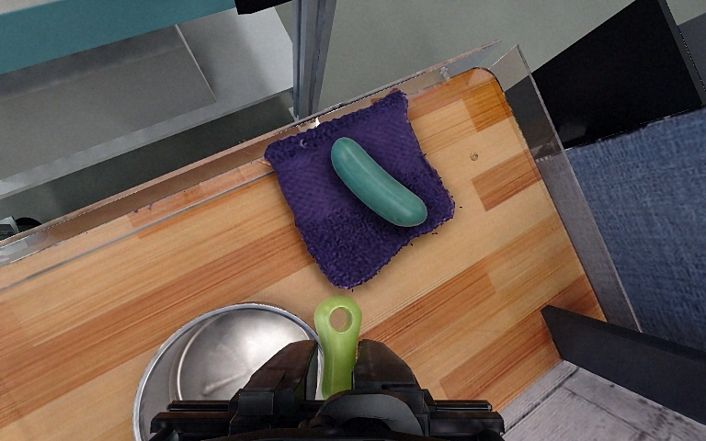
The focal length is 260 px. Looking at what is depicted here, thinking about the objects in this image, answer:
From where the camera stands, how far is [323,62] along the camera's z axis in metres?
0.416

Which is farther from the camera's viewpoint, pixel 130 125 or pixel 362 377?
pixel 130 125

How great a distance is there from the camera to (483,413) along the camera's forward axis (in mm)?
76

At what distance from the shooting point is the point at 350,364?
0.373ft

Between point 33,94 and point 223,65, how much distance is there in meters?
0.268

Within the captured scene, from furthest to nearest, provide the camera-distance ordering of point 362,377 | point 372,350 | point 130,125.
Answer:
1. point 130,125
2. point 372,350
3. point 362,377

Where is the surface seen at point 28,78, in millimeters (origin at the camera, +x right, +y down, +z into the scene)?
(-371, -163, 302)

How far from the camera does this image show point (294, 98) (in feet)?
1.796

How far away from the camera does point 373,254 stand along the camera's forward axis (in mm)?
173

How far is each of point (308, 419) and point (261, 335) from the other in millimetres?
107

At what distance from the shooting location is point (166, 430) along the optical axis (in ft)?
0.237

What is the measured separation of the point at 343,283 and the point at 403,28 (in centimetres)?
89.4

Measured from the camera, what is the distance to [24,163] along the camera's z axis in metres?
0.398

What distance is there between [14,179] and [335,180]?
575 mm

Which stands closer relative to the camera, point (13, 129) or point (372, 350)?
point (372, 350)

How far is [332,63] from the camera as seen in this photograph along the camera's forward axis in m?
0.740

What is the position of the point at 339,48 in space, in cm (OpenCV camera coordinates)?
(-3.8, -48.9, 74.7)
